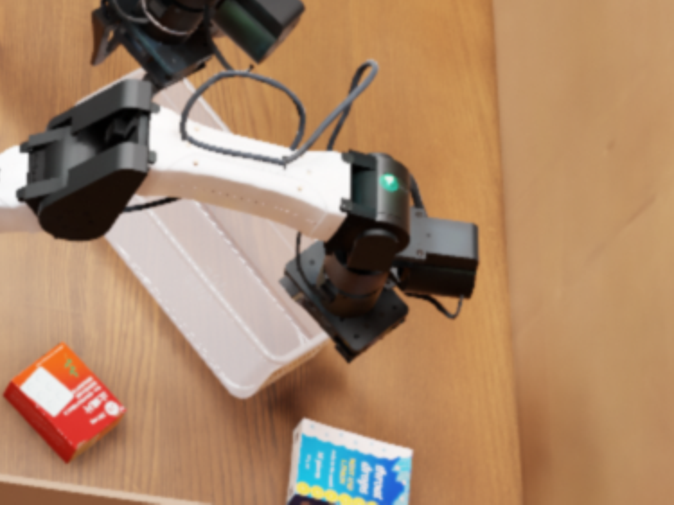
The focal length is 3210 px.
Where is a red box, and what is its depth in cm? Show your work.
Location: (69, 392)
Edge pixels: (30, 365), (98, 439)
Apparent size = √((98 - 30)² + (439 - 365)²) = 100 px
Physical size ≈ 9.1 cm
Depth = focal length · physical size / apparent size = 3210 · 9.1 / 100 = 292.1 cm
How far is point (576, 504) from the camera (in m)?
2.960
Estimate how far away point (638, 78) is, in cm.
303.6
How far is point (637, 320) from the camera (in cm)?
292.8
